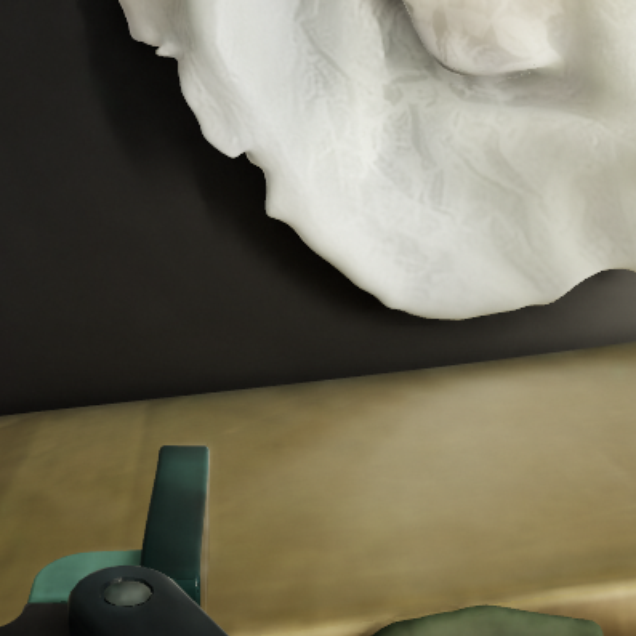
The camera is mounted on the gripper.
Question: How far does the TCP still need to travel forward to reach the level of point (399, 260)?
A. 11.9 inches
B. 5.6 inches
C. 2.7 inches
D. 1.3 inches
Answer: A

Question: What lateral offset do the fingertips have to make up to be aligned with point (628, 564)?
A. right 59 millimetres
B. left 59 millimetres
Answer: A

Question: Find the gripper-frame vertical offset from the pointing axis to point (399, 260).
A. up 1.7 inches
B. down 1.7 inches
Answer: B

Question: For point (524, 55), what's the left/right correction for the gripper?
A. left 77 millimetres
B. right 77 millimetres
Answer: B

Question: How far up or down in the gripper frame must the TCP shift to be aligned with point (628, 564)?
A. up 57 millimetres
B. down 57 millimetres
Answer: B

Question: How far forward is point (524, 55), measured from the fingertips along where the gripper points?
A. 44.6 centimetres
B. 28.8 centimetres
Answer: B

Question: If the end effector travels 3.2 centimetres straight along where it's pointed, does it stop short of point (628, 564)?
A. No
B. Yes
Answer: B

